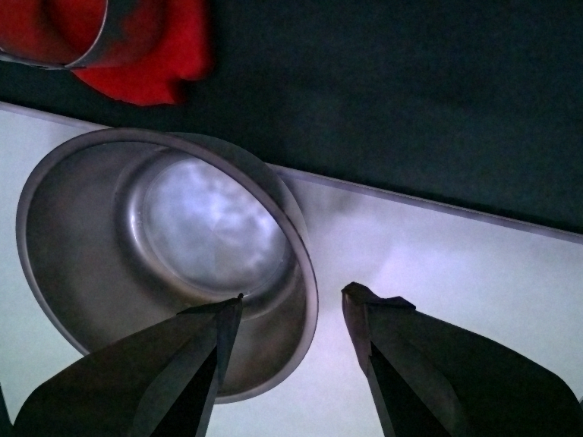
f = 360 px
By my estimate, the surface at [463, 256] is 6.4 in from the camera.
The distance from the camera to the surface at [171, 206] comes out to 7.1 in.
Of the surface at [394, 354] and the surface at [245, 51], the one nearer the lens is the surface at [394, 354].
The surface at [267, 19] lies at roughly 5.7 in from the camera.
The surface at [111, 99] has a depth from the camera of 6.8 in.
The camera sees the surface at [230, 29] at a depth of 5.9 in.
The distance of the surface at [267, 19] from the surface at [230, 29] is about 0.6 in.
